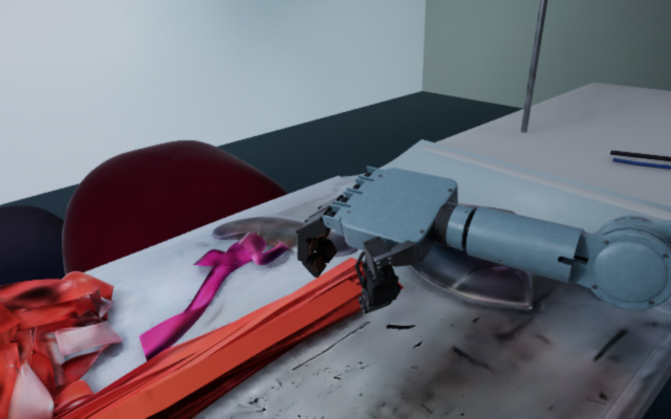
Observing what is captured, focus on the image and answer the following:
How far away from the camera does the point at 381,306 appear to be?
0.465m

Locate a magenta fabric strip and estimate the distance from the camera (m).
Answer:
[170,336], 0.575 m

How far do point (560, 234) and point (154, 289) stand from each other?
0.572 m

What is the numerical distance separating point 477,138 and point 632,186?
42.9cm

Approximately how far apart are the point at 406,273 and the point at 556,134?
853 mm

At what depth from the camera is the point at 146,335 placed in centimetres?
57.0

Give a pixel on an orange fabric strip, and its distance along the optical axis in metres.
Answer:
[230, 359], 0.503 metres

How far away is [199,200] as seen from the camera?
1.245 metres

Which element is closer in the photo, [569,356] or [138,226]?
[569,356]

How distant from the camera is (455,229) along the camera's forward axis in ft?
1.339

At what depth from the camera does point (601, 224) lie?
855mm

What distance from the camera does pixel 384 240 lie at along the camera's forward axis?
1.368ft

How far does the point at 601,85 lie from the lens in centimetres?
178.6

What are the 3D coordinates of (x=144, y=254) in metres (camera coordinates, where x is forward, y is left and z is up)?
(0.777, 0.339, -0.079)

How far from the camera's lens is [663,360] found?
0.527 m

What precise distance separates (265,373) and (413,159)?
814 millimetres

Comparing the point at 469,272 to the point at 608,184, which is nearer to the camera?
the point at 469,272

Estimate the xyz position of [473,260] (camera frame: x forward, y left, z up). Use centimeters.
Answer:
(63.4, -19.9, -7.4)

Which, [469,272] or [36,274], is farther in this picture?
[36,274]
